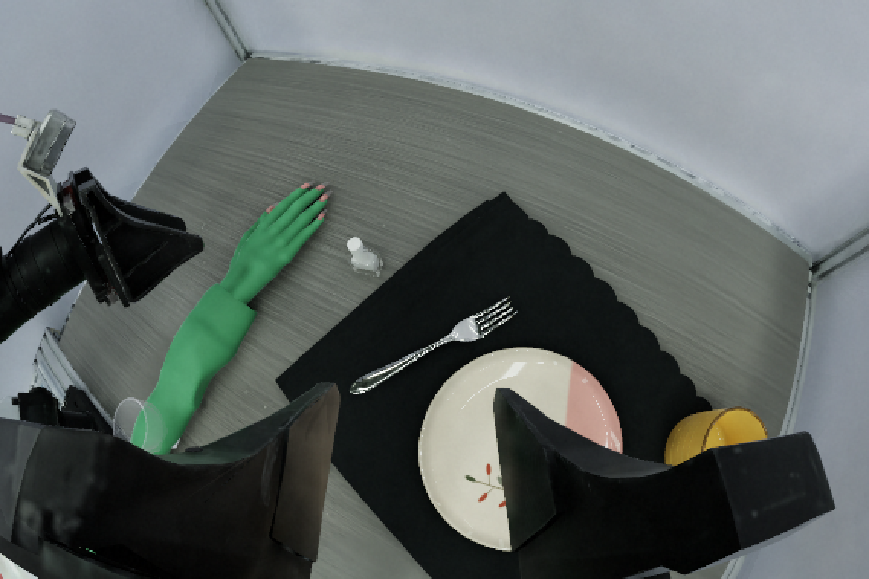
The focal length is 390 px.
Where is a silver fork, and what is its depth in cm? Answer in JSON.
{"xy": [465, 332], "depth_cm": 41.8}
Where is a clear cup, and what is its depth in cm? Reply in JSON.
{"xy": [155, 420], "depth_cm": 38.1}
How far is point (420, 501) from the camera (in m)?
0.39
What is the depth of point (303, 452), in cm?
10.4
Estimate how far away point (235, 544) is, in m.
0.06
